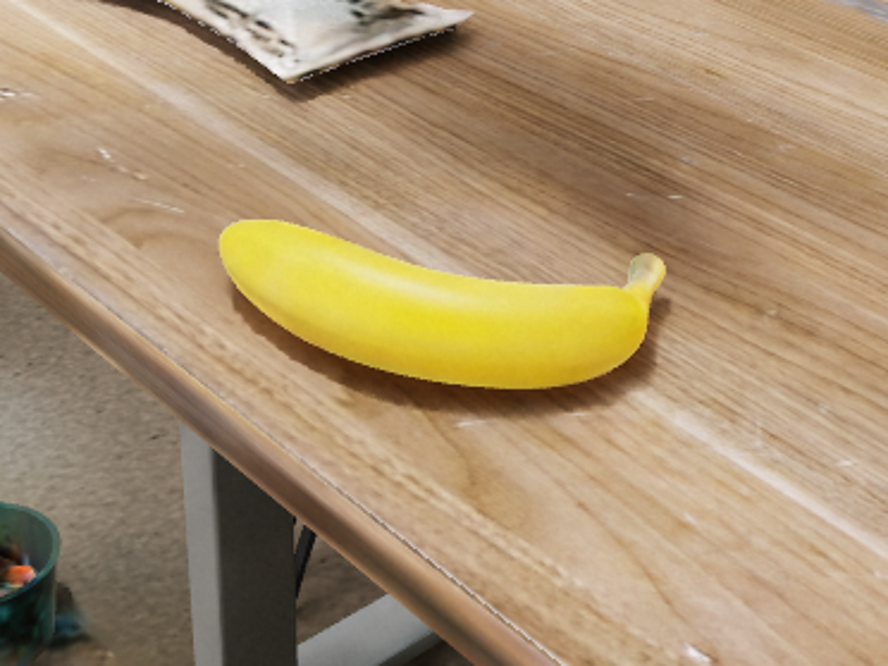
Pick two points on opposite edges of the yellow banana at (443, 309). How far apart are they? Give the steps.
True span ≈ 14.0 cm
Edge pixels: (241, 291), (646, 327)
Span in the image = √((646 − 241)² + (327 − 291)²) = 407 px
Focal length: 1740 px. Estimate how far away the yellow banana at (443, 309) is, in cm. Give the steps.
Distance = focal length × true span ÷ span in the image = 1740 × 14.0 ÷ 407 = 59.9 cm
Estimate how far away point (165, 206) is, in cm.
68.2
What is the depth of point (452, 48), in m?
0.84
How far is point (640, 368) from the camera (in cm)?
60.2
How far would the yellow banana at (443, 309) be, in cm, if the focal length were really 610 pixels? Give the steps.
Distance = focal length × true span ÷ span in the image = 610 × 14.0 ÷ 407 = 21.0 cm
